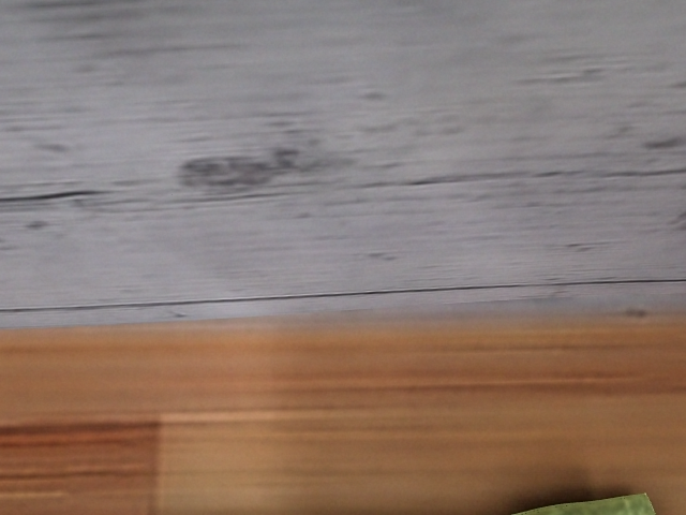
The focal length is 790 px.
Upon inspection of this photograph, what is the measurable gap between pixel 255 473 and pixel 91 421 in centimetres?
3.6

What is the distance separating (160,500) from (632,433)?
99 millimetres

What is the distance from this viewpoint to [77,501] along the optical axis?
160 mm

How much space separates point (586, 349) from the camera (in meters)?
0.171

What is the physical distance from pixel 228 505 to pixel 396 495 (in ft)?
0.111

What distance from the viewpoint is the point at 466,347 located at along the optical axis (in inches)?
6.73

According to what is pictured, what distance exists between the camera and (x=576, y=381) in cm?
16.9

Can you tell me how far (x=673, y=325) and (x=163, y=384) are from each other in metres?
0.111

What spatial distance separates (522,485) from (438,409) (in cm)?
2.3

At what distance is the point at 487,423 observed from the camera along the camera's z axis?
0.543ft

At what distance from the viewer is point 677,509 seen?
16.0 centimetres

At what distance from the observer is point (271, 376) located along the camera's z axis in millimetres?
169

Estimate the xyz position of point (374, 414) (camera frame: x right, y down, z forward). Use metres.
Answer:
(0.007, 0.033, 0.166)

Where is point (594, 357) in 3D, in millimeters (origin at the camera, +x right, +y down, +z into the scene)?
(54, 22, 170)

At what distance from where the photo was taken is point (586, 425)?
166 mm

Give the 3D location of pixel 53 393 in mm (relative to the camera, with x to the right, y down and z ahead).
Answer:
(-61, 29, 167)

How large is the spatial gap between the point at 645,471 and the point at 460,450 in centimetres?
3.8

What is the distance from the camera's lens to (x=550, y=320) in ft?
0.568
